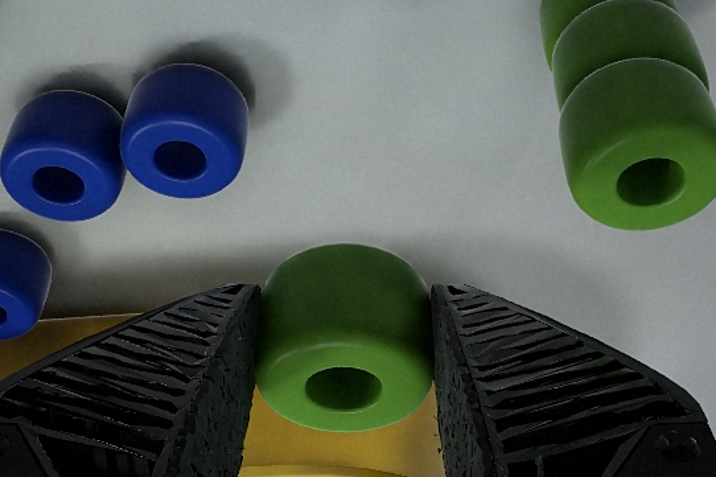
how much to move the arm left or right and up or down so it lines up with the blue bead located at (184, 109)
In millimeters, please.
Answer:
36 millimeters to the left and 12 millimeters up
